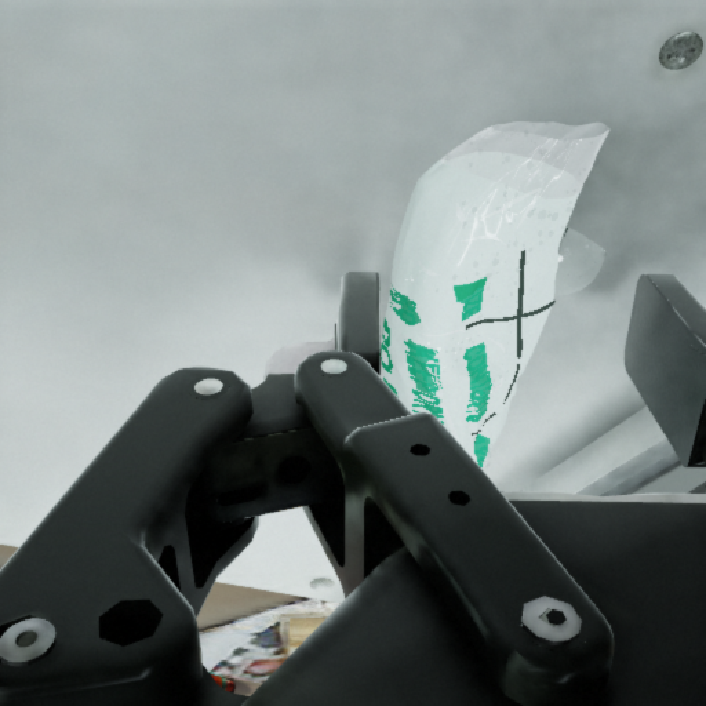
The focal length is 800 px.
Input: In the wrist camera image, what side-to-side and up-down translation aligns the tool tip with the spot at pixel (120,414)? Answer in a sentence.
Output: Move the gripper 9.7cm to the left and 5.1cm down.
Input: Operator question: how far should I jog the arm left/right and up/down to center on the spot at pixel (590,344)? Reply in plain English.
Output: 2.8cm to the right and 2.2cm down in the end effector's frame.
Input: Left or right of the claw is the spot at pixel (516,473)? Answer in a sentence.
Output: The answer is right.
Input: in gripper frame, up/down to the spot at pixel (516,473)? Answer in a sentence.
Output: I'd say 8.3cm down.
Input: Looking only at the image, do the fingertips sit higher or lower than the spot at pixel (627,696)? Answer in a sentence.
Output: The fingertips are higher in the image.
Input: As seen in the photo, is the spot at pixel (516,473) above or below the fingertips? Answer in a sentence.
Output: The spot at pixel (516,473) appears below the fingertips in the photo.
